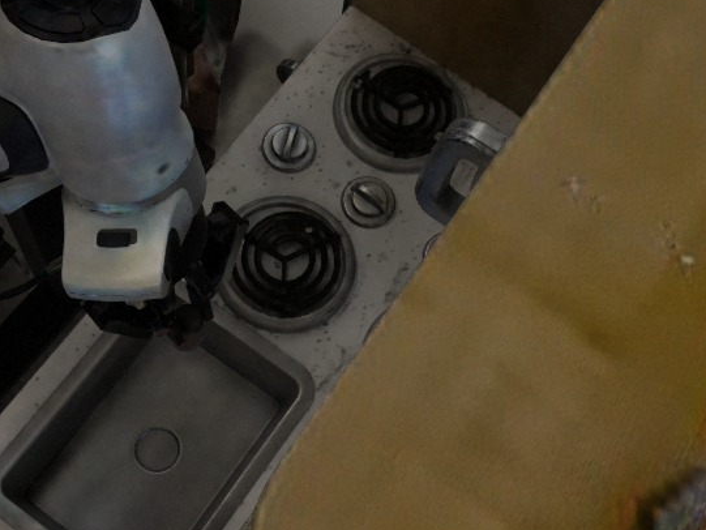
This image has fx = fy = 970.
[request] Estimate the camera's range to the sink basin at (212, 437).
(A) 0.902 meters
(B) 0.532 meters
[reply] A
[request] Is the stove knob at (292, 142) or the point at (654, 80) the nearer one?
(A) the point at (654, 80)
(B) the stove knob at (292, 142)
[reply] A
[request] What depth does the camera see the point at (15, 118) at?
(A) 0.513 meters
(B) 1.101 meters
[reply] A
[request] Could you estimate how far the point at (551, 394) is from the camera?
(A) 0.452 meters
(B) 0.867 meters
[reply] A
